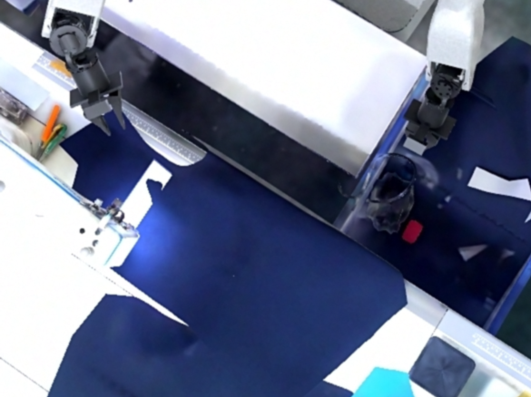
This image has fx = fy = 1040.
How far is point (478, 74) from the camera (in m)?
2.330
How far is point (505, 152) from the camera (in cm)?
230.9
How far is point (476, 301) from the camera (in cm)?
238.8
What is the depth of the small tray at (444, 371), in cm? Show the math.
True size ≈ 9.9 cm
Edge pixels: (419, 356), (464, 384)
Apparent size = √((464 - 419)² + (384 - 356)²) = 53 px
Depth = focal length × true size / apparent size = 1040 × 9.9 / 53 = 194.3 cm
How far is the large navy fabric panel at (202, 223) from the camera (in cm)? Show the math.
True size ≈ 69.2 cm
Edge pixels: (89, 124), (351, 355)
Apparent size = √((351 - 89)² + (355 - 124)²) = 349 px
Depth = focal length × true size / apparent size = 1040 × 69.2 / 349 = 206.2 cm
